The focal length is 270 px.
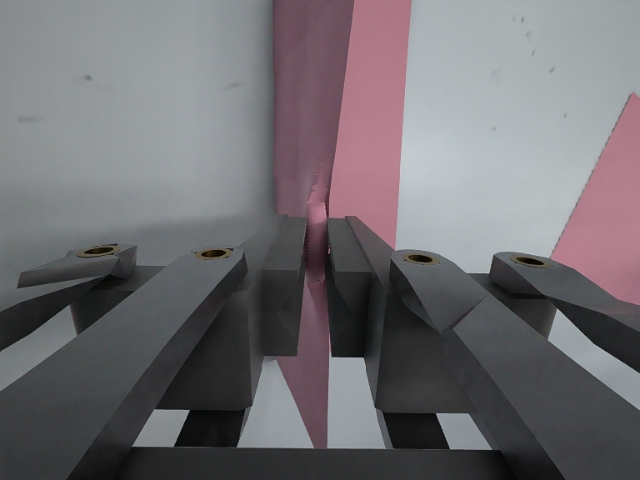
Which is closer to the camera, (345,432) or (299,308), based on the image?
(299,308)

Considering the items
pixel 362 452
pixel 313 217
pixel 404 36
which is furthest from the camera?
pixel 404 36

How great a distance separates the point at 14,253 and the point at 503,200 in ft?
1.266

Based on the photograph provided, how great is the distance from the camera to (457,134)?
240 millimetres

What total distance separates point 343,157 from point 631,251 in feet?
1.264

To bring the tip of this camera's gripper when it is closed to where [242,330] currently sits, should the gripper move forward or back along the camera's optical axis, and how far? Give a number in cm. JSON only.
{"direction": "back", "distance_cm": 6.4}

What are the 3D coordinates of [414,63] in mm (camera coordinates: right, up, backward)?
(75, 141, -217)

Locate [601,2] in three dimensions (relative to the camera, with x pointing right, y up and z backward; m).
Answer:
(0.263, 0.223, -0.255)

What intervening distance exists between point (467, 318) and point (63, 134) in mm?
232

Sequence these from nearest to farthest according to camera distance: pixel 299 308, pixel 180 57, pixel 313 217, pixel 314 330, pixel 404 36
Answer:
pixel 299 308 → pixel 313 217 → pixel 314 330 → pixel 180 57 → pixel 404 36

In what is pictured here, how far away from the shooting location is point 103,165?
0.174 meters

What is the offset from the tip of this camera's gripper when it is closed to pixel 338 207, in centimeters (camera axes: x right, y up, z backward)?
(1.7, 2.8, -11.1)

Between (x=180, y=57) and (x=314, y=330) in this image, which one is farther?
(x=180, y=57)

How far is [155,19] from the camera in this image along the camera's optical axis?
16.8 cm

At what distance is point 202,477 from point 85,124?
22.1 centimetres

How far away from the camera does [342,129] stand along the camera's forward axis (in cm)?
21.1

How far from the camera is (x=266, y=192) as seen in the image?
205 millimetres

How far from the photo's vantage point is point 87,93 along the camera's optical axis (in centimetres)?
16.6

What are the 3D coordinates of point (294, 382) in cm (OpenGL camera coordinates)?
(-1.7, -9.4, -18.1)

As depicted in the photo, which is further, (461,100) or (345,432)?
(345,432)

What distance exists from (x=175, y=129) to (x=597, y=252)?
44.7 centimetres

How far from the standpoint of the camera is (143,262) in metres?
0.191

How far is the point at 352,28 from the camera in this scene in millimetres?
199

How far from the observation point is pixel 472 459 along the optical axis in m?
0.020

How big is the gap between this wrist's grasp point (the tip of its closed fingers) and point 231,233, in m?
0.114

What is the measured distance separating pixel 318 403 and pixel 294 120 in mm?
155

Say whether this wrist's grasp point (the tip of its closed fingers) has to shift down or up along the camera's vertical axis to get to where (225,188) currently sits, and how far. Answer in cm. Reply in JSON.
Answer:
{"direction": "up", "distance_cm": 3.9}
